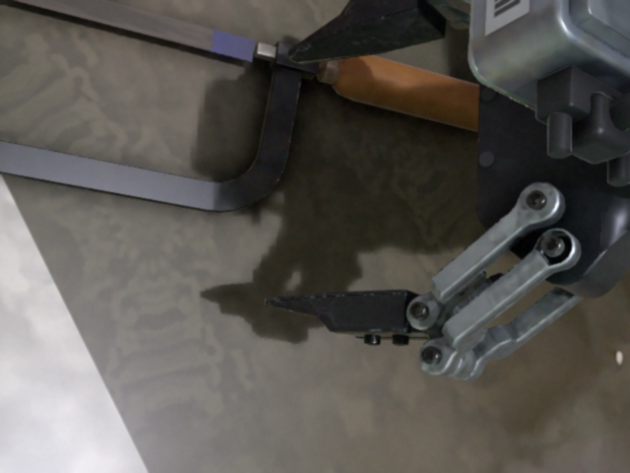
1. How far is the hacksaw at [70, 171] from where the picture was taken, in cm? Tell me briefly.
The depth is 32 cm.
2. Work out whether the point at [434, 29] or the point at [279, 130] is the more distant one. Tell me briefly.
I think the point at [279, 130].
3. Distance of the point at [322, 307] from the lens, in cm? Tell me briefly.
Looks like 24 cm.
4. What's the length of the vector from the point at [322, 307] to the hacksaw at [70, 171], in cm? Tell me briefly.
approx 14 cm
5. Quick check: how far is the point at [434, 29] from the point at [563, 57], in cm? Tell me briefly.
Roughly 12 cm.
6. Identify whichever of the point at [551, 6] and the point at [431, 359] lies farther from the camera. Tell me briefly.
The point at [431, 359] is farther.
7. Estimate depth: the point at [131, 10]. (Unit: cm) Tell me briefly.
I'd say 34 cm.
